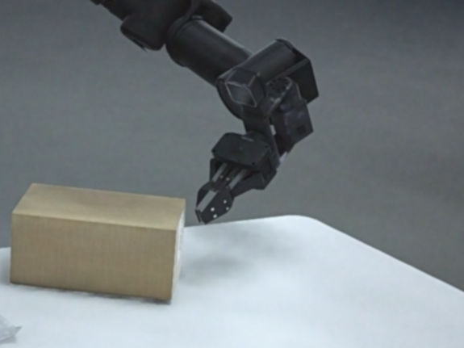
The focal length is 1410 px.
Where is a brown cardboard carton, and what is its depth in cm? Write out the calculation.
Location: (131, 261)
Edges: (11, 232), (182, 250)
Size in pixels = √((182 - 11)² + (250 - 232)²) = 172 px
Real size ≈ 23.1 cm
Distance = focal length · real size / size in pixels = 1410 · 23.1 / 172 = 189.4 cm
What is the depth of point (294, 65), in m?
2.062
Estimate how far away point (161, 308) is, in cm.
188.0
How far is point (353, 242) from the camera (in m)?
2.226
